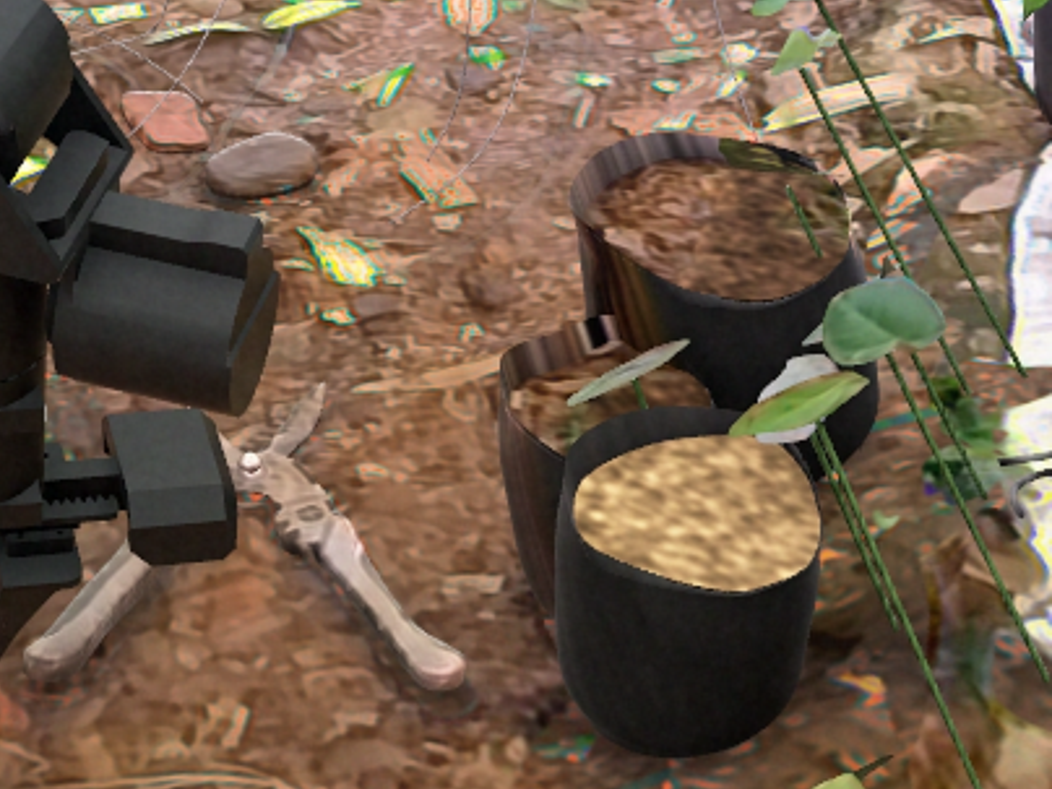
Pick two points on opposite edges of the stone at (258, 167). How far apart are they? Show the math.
Physical size ≈ 5.4 cm
Opposite edges: (205, 181), (314, 154)
Apparent size = √((314 - 205)² + (181 - 154)²) = 112 px
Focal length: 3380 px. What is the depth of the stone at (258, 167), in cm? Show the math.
Distance from the camera = focal length · physical size / apparent size = 3380 · 5.4 / 112 = 163.0 cm
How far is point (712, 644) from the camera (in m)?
1.215
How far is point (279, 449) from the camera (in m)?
1.388
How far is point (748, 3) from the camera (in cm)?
167.1
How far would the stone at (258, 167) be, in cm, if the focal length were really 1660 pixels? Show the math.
Distance from the camera = focal length · physical size / apparent size = 1660 · 5.4 / 112 = 80.0 cm
